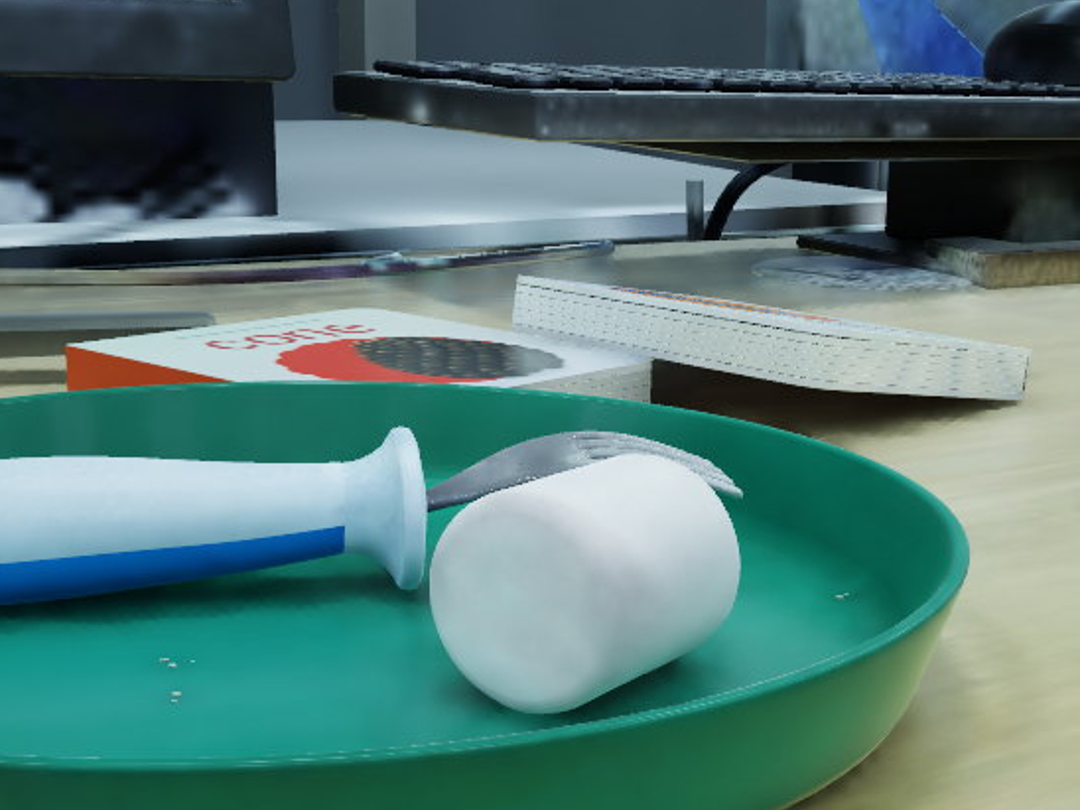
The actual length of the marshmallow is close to 0.04m.
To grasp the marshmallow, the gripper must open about 0.03m.
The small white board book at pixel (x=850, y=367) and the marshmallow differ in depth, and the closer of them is the marshmallow.
